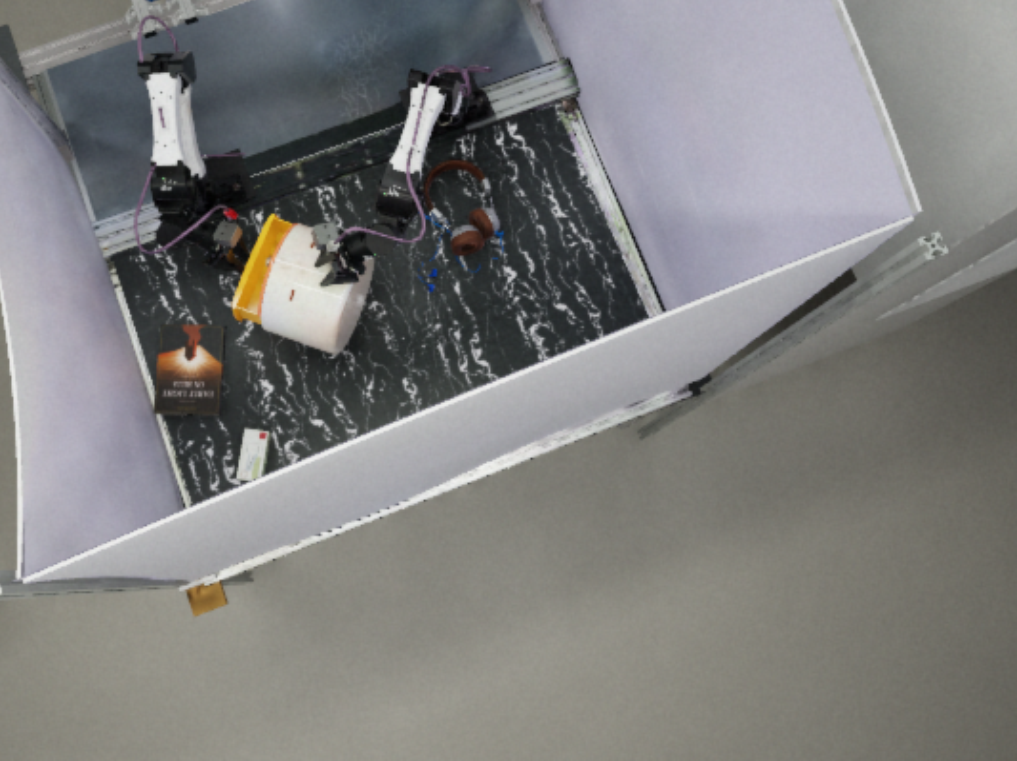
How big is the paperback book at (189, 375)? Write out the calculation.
Actual size ≈ 20.2 cm
Edges: (187, 413), (192, 324)
Size in pixels = √((192 - 187)² + (413 - 324)²) = 89 px
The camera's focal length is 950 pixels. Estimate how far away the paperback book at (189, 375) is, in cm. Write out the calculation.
Distance from the camera = focal length × actual size / size in pixels = 950 × 20.2 / 89 = 215.6 cm
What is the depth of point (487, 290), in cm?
216.5
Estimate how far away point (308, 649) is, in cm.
274.2
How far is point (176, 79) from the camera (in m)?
1.879
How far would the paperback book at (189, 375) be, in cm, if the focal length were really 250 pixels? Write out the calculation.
Distance from the camera = focal length × actual size / size in pixels = 250 × 20.2 / 89 = 56.7 cm
